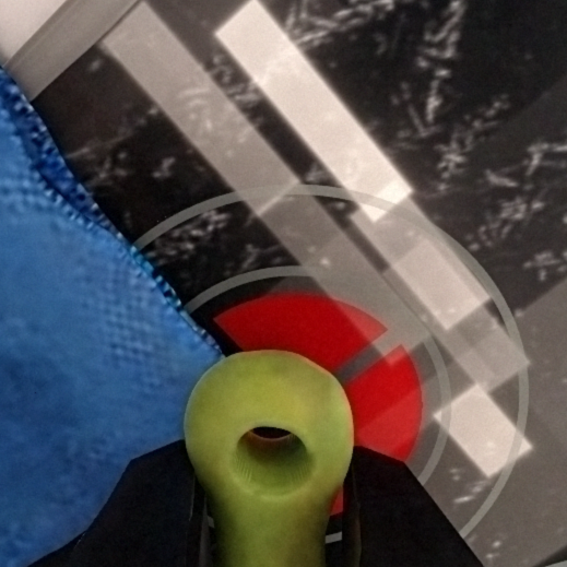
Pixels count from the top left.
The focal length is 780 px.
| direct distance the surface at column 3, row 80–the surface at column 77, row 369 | 0.05 m |
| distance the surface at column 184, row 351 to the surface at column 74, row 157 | 0.04 m |
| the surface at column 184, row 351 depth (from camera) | 0.14 m |
